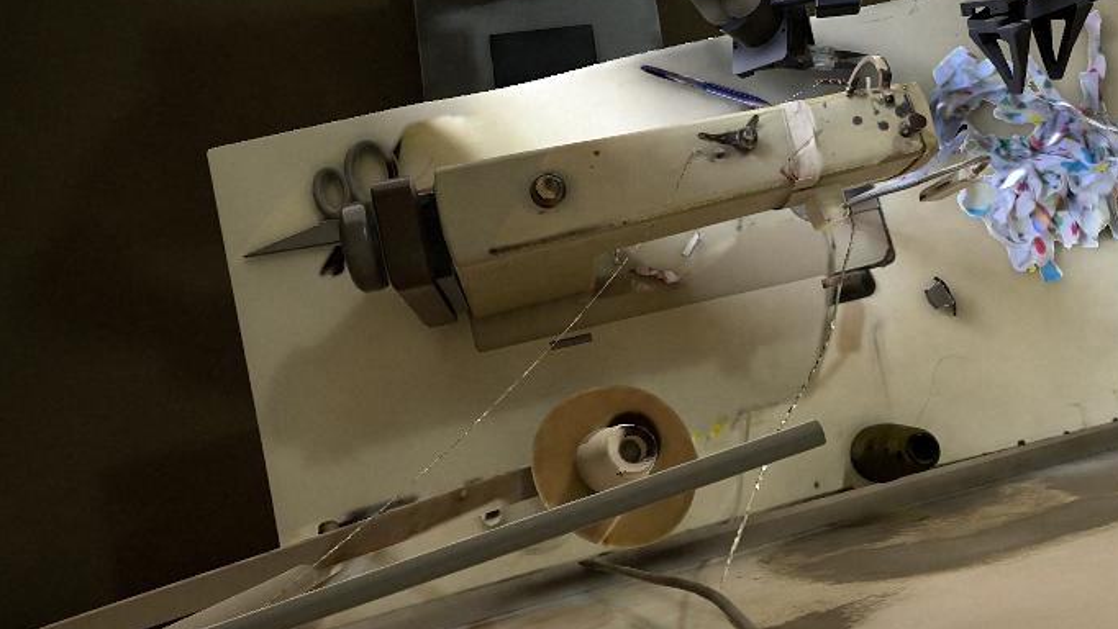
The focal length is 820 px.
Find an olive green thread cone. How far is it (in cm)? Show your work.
Location: (882, 457)
Endpoints: (886, 422), (902, 476)
Size in the image = sqrt((902 - 886)**2 + (476 - 422)**2) = 56 px
True size ~ 5.4 cm
Distance from the camera = focal length * true size / size in the image = 820 * 5.4 / 56 = 79.1 cm
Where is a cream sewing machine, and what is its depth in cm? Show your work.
Location: (495, 215)
Endpoints: (390, 282), (937, 142)
Size in the image = sqrt((937 - 390)**2 + (282 - 142)**2) = 565 px
True size ~ 47.9 cm
Distance from the camera = focal length * true size / size in the image = 820 * 47.9 / 565 = 69.5 cm
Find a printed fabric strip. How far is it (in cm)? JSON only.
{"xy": [1092, 102], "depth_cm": 94.3}
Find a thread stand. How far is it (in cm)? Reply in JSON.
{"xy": [648, 502], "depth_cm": 23.5}
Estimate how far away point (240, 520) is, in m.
1.610
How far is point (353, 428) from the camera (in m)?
0.870
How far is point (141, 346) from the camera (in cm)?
166.0
